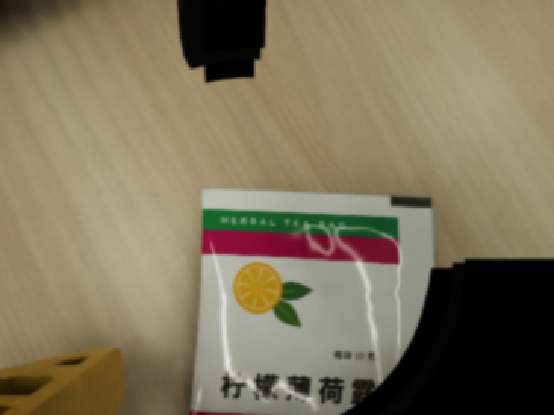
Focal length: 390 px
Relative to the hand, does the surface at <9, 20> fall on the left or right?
left
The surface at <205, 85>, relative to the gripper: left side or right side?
left
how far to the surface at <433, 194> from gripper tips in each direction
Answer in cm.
4.7 to the right, then 3.5 up, then 3.6 forward
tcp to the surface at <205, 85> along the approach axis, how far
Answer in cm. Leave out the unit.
5.7
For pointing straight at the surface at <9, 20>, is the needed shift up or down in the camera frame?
up
